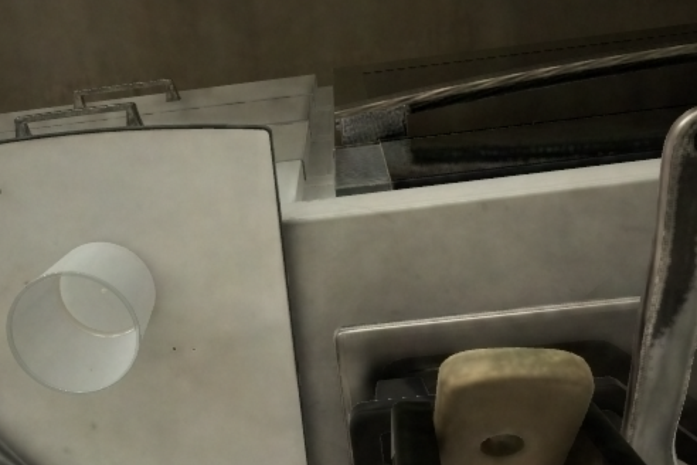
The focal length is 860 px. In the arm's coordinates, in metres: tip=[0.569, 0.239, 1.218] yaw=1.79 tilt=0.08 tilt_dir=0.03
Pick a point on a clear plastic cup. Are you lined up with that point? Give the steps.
Clear plastic cup: at (95, 291)
Going straight down, the gripper lands at: (351, 22)
Error right in the picture ≈ -0.168 m
Error up in the picture ≈ -0.091 m
Picture right, in the arm's axes = (cos(yaw), sin(yaw)) = (cos(1.79), sin(1.79)) = (-0.217, 0.976)
Picture up, in the arm's axes = (-sin(yaw), cos(yaw)) = (-0.976, -0.217)
Move = error right × picture right + error up × picture up = -0.168 × (-0.217, 0.976) + (-0.091) × (-0.976, -0.217) = (0.125, -0.144) m
New position = tip + move = (0.569, 0.239) + (0.125, -0.144) = (0.694, 0.095) m
Distance to move = √(0.125² + (-0.144)²) = 0.191 m
Lined up (within 0.02 m)? 0.191 ≥ 0.02, so no
